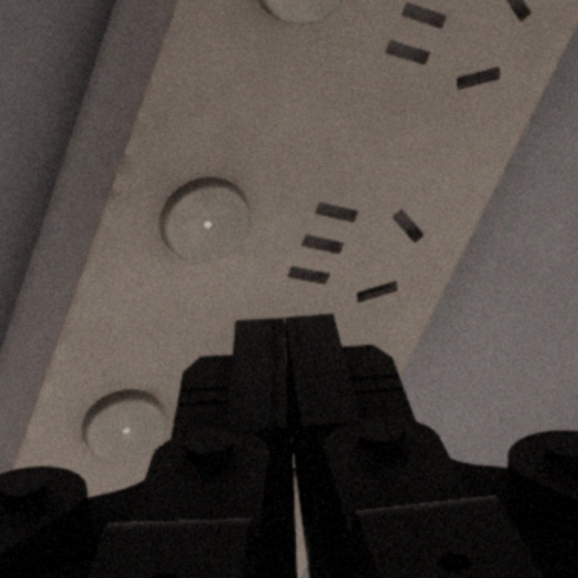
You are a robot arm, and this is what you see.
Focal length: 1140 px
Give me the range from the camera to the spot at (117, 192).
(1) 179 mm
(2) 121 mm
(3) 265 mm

1

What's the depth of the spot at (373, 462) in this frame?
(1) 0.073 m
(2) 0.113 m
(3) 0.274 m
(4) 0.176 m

2

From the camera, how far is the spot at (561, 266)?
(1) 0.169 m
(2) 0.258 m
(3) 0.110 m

2

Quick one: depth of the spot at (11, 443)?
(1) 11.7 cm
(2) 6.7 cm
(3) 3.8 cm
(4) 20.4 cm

4

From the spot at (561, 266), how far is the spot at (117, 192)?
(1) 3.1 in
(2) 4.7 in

2

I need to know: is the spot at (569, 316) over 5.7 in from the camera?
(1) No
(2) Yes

2

